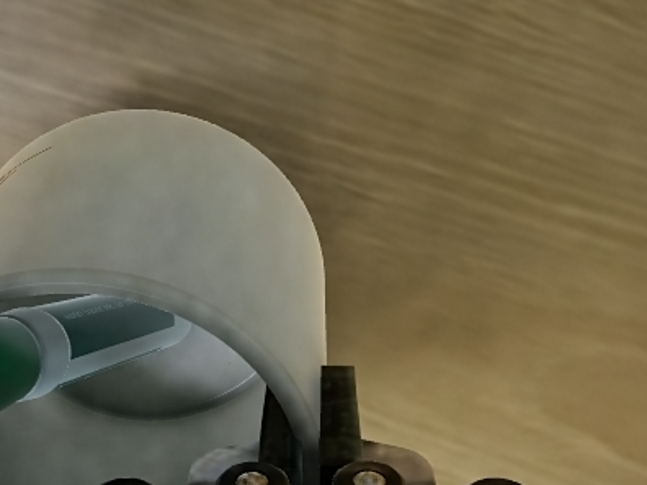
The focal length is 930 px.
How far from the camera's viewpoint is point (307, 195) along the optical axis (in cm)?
29.2

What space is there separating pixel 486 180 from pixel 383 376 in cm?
7.4

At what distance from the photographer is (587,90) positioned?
28.4cm

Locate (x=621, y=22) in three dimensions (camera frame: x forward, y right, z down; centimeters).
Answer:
(27.8, 8.9, -6.6)

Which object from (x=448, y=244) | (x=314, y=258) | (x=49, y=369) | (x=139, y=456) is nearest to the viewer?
(x=49, y=369)

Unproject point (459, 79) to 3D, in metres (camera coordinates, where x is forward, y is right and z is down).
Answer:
(0.282, 0.041, -0.049)

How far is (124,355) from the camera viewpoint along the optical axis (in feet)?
0.69

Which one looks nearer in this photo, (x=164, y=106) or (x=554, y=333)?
(x=164, y=106)

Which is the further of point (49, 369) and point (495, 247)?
point (495, 247)

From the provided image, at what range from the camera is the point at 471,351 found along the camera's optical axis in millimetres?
311

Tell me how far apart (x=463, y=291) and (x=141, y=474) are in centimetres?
11.8

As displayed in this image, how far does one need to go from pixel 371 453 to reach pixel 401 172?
0.452 feet

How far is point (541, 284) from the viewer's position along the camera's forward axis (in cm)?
30.4

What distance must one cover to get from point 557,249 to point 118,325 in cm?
15.5

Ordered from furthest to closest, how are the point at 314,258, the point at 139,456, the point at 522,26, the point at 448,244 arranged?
the point at 448,244 → the point at 522,26 → the point at 139,456 → the point at 314,258

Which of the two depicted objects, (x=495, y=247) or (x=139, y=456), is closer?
(x=139, y=456)

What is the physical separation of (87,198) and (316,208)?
121mm

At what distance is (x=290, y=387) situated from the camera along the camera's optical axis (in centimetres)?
16.1

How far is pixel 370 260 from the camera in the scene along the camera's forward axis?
0.984ft

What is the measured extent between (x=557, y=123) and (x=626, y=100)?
22mm

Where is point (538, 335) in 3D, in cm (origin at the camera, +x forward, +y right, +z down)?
(31.0, 7.1, 3.1)

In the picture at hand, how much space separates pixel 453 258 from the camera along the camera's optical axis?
30.0cm

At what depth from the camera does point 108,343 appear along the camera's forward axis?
19.6 cm
